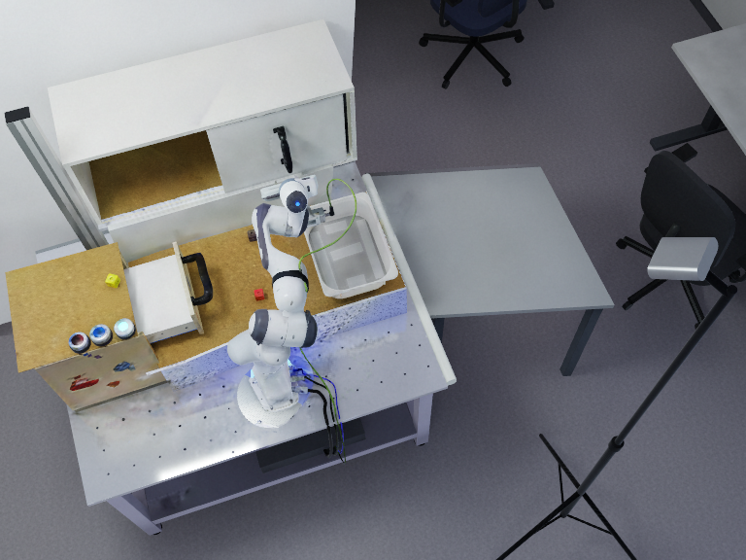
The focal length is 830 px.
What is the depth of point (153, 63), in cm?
295.6
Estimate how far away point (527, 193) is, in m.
3.631
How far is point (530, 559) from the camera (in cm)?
366.5
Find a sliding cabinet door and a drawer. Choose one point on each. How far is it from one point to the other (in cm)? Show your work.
Sliding cabinet door: pixel (253, 161), depth ~ 304.5 cm
Drawer: pixel (151, 282), depth ~ 310.7 cm
Difference in the image plane ~ 59.1 cm
Depth difference = 310.7 - 304.5 = 6.2 cm
Total distance = sqrt(difference in the image plane**2 + depth difference**2) = sqrt(59.1**2 + 6.2**2) = 59.4 cm
